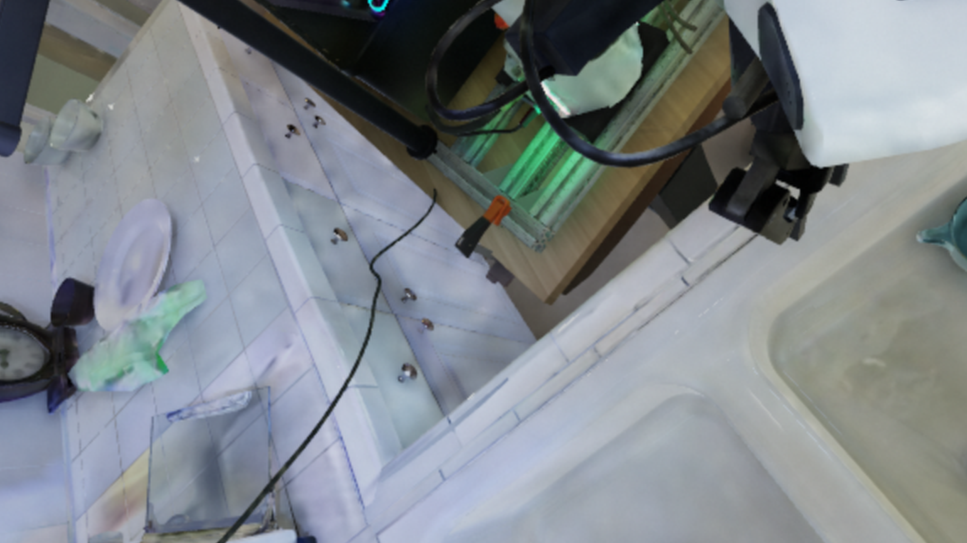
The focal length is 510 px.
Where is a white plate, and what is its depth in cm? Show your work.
Pixel: (120, 270)
Edges: (106, 330), (158, 200)
Apparent size = sqrt((158 - 106)^2 + (330 - 200)^2) = 140 px
Real size: about 25.6 cm
Distance from the camera = focal length * real size / apparent size = 510 * 25.6 / 140 = 93.3 cm
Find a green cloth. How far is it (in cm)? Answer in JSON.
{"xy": [107, 363], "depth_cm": 89.9}
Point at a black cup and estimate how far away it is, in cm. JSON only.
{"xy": [66, 307], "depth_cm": 103.5}
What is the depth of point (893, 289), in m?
0.571
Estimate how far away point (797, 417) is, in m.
0.443
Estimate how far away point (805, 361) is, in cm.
59.4
